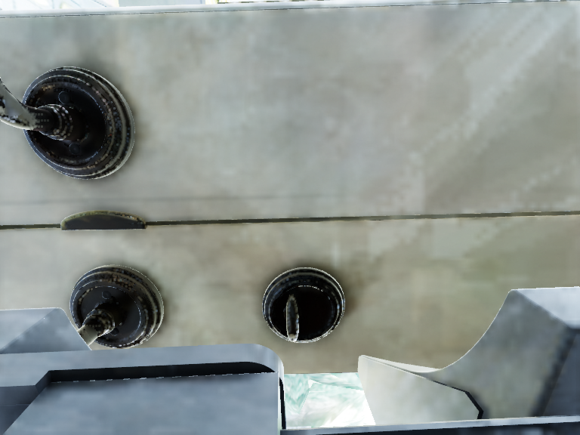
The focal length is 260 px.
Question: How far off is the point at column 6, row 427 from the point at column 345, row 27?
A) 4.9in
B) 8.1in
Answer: B

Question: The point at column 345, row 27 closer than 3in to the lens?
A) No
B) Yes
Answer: A

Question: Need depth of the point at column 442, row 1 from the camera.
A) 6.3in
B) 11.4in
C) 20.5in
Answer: A

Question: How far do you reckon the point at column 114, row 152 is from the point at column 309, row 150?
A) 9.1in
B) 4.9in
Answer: B

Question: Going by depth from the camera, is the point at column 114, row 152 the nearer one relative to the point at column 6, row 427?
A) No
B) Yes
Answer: A

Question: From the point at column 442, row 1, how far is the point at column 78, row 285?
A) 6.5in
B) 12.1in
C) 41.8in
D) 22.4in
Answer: B

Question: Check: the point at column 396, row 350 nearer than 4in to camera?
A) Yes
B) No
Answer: B

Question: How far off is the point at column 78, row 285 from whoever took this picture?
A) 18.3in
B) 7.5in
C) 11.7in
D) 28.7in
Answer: B

